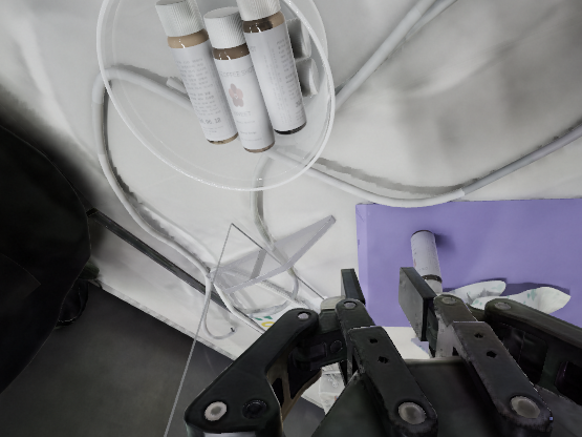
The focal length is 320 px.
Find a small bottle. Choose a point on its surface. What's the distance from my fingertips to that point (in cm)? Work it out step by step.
Where the fingertips would meet: pixel (376, 284), depth ≈ 17.1 cm
Small bottle: pixel (263, 26), depth ≈ 16.2 cm
Forward = object depth - fingertip depth = 16.2 - 17.1 = -0.9 cm
Right of the fingertips ≈ -5.9 cm
Down from the fingertips ≈ -13.3 cm
Distance = √(forward² + right² + down²) = √((-0.9)² + (-5.9)² + (-13.3)²) = 14.6 cm
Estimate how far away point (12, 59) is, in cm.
23.4
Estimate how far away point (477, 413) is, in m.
0.077
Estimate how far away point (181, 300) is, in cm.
50.4
